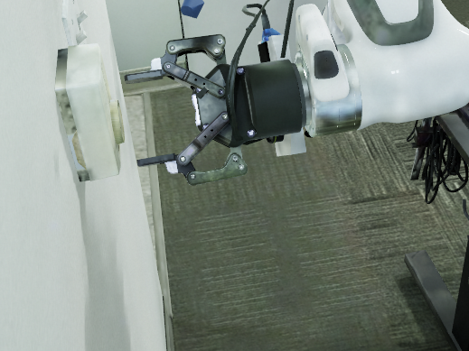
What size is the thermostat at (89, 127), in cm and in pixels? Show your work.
Physical span ≈ 13.2 cm
Opposite edges: (72, 46), (101, 178)
Span in pixels = √((101 - 72)² + (178 - 46)²) = 135 px
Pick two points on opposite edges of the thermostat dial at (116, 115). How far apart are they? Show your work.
Physical span ≈ 4.2 cm
Opposite edges: (114, 100), (120, 143)
Span in pixels = √((120 - 114)² + (143 - 100)²) = 43 px
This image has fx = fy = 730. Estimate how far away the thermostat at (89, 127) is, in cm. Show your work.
Distance from the camera = focal length · physical span / span in pixels = 730 · 13.2 / 135 = 71.4 cm
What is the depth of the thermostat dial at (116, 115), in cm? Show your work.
Distance from the camera = focal length · physical span / span in pixels = 730 · 4.2 / 43 = 71.3 cm
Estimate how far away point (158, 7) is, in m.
2.623
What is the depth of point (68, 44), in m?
0.781
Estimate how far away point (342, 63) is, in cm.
69.4
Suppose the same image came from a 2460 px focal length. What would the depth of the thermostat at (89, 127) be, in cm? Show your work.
Distance from the camera = focal length · physical span / span in pixels = 2460 · 13.2 / 135 = 240.5 cm
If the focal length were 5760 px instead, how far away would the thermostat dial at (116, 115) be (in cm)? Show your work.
Distance from the camera = focal length · physical span / span in pixels = 5760 · 4.2 / 43 = 562.6 cm
